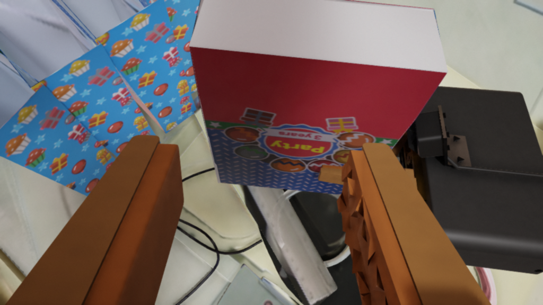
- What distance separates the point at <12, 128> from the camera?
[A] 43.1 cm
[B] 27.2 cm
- B
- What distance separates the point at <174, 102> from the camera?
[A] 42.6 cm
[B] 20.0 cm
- A
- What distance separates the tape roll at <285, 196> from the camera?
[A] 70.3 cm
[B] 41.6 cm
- B
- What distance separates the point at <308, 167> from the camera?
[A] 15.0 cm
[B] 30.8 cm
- B
